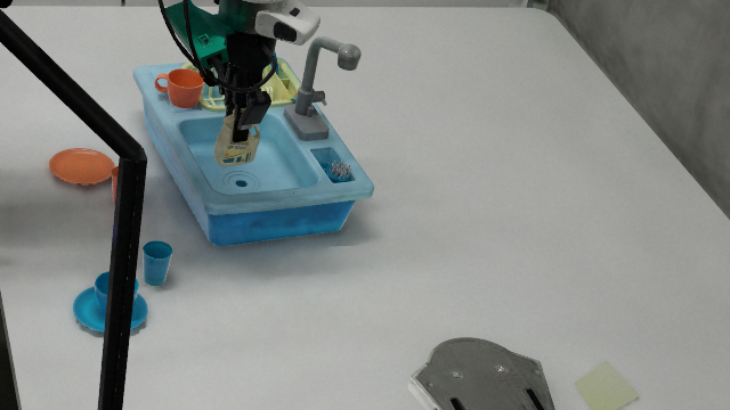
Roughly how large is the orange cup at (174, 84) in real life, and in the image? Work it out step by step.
Actual span: about 7.3 cm
Edge pixels: (156, 77), (200, 94)
Apparent span = sqrt((200 - 156)^2 + (94 - 77)^2) = 47 px
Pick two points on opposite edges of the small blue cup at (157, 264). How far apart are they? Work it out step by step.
Actual span: about 6.3 cm
Edge pixels: (157, 240), (157, 285)
Apparent span = 285 - 240 = 45 px
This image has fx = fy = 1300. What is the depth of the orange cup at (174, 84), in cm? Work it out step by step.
Depth = focal length * actual span / apparent span = 1300 * 7.3 / 47 = 201.9 cm
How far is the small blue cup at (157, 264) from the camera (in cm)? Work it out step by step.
Depth = focal length * actual span / apparent span = 1300 * 6.3 / 45 = 182.0 cm
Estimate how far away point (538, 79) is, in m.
2.513
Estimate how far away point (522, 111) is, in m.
2.401
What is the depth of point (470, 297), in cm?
192.2
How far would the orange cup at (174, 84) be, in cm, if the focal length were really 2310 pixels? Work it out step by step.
Depth = focal length * actual span / apparent span = 2310 * 7.3 / 47 = 358.8 cm
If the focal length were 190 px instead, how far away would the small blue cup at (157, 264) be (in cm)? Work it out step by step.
Depth = focal length * actual span / apparent span = 190 * 6.3 / 45 = 26.6 cm
